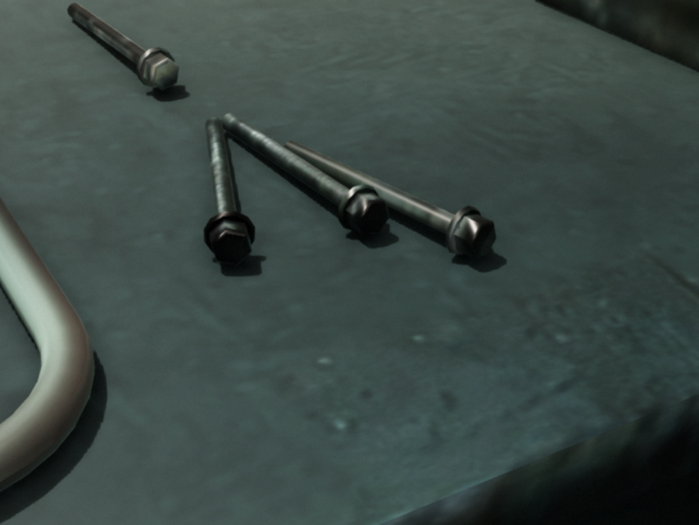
The camera is separated from the long silver bolt at pixel (x=152, y=66) by 31.3 cm.
In this photo, of the surface at (x=6, y=461) and the surface at (x=215, y=247), the more distant one is the surface at (x=215, y=247).
In the real scene, the long silver bolt at pixel (x=152, y=66) and the surface at (x=65, y=359) are separated by 12.1 cm, point to point.
When the surface at (x=216, y=241) and the surface at (x=585, y=20) are compared by camera distance, the farther is the surface at (x=585, y=20).
The distance between the camera and the surface at (x=223, y=204) comes out to 26.1 cm.
The estimated depth of the surface at (x=71, y=339) from the camera is 21.7 cm.
